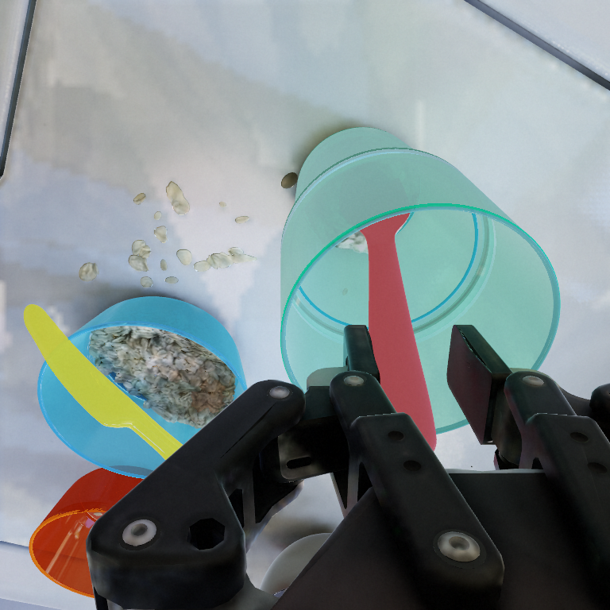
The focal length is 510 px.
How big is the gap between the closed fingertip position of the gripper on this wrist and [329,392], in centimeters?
5.0

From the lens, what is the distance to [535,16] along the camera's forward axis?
0.787 feet

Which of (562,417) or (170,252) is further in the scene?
(170,252)

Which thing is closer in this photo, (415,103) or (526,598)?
(526,598)

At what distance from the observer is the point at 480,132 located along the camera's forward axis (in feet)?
0.867

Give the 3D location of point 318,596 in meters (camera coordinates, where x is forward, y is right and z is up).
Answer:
(0.071, 0.002, -0.040)

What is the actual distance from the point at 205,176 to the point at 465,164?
138mm

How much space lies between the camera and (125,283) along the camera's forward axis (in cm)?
30.2

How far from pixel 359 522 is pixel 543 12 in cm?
25.3

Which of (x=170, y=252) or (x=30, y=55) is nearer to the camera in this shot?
(x=30, y=55)

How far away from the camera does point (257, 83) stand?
0.811 feet

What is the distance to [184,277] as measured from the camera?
0.300 metres

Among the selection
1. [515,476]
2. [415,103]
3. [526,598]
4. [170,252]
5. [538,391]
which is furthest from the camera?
[170,252]

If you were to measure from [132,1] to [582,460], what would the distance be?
248 millimetres

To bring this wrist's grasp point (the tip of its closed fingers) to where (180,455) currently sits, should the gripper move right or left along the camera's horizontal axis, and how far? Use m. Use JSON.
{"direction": "left", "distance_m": 0.057}

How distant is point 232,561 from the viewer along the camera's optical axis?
0.076 metres

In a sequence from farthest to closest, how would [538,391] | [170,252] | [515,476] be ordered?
[170,252] > [538,391] > [515,476]

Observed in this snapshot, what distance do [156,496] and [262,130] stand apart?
0.210 meters

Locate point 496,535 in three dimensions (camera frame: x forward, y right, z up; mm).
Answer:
(82, 30, -37)

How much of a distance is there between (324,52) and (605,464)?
0.216 m

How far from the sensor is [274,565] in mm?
404

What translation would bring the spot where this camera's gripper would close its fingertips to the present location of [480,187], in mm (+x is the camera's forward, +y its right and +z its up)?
(108, 61, 79)

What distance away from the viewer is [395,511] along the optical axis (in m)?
0.079

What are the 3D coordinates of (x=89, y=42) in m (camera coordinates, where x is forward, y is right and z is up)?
(0.237, -0.100, 0.121)

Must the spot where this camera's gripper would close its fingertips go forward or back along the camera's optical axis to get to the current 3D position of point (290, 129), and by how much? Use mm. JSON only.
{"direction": "forward", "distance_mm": 87}

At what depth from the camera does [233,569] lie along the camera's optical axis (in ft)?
0.250

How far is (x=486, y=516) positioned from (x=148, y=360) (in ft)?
0.870
